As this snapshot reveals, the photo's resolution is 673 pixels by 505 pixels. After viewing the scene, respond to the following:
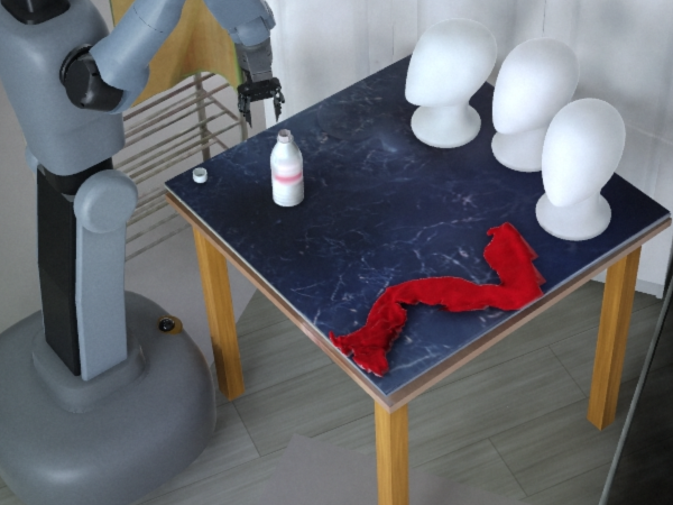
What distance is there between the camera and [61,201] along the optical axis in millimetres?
3012

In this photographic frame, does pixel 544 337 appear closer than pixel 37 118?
No

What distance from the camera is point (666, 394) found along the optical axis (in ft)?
11.89

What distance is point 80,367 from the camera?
3.29 metres

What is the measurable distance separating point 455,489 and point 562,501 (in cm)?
26.0

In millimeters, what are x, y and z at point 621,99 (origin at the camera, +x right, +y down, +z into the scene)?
(698, -374, 3419)

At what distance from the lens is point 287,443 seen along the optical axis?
356.7 centimetres

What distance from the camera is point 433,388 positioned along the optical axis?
3.67 meters

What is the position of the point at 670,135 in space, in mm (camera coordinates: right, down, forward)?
(821, -288, 3439)

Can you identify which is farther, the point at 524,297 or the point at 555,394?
the point at 555,394

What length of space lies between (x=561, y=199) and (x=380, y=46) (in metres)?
0.89

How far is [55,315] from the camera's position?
326.2 centimetres

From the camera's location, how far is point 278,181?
10.015 feet

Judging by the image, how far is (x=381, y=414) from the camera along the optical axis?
2884mm

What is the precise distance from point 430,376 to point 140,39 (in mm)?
865

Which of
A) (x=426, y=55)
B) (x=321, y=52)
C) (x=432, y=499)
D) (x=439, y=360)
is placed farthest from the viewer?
(x=321, y=52)

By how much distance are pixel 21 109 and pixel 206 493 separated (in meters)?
1.15
